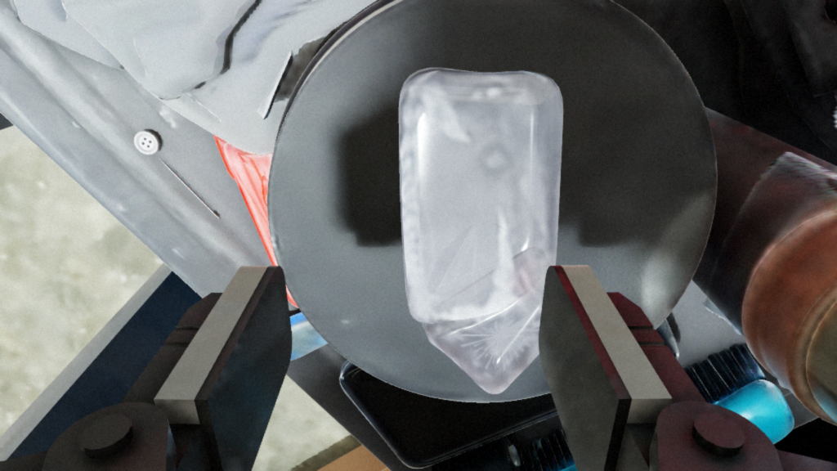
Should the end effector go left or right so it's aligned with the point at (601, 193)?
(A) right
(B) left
(A)
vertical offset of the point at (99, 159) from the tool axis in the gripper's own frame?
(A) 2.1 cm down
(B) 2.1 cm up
(A)
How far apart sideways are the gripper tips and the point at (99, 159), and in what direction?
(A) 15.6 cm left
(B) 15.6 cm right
(A)
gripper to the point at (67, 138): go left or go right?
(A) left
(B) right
(A)
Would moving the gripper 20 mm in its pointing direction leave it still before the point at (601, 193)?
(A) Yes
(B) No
(A)
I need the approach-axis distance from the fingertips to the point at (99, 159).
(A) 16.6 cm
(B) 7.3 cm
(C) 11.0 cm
(A)
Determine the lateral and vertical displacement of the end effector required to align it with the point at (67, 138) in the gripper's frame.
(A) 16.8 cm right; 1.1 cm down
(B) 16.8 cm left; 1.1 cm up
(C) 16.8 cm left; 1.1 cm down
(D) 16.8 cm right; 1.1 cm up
(C)
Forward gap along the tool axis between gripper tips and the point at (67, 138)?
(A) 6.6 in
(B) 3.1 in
(A)
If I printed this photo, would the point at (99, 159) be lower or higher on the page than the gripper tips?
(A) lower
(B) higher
(B)
